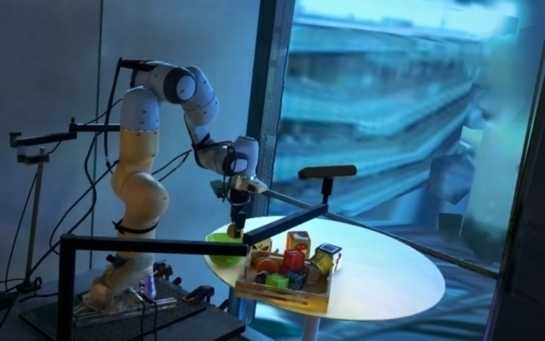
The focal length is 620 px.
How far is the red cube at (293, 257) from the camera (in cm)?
225.5
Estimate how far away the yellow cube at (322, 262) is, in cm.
221.4
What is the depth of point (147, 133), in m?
1.74
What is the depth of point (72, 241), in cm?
133.3
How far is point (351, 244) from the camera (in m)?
2.55
